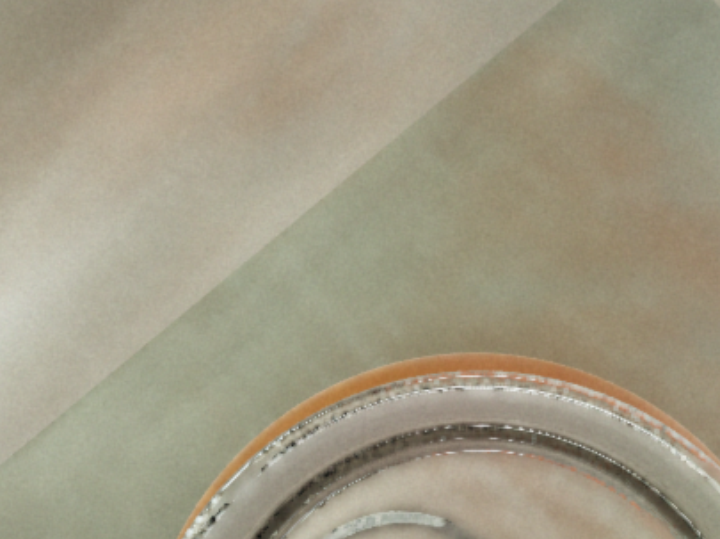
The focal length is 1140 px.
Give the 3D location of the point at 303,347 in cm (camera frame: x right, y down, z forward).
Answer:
(-0.9, 1.3, 19.1)

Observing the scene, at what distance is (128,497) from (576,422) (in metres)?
0.118

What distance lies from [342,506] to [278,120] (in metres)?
0.113

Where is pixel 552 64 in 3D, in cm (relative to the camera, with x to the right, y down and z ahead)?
(3.3, -3.5, 19.5)

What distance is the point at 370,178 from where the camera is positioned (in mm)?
194

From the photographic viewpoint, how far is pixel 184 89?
0.189 m

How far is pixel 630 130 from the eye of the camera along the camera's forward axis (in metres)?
0.192

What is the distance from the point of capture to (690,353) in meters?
0.187

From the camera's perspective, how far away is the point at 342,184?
19.4 centimetres

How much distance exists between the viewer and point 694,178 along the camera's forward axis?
0.190 meters

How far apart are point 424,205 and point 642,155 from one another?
0.038 meters

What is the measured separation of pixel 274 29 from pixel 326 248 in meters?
0.037

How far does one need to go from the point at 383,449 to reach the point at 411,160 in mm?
107

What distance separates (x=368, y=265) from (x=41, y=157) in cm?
5.5

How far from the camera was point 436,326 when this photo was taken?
0.190 m

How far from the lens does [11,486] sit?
192 millimetres

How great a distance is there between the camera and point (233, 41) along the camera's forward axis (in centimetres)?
18.9

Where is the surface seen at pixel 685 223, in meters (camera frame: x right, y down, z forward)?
(0.055, -0.008, 0.190)
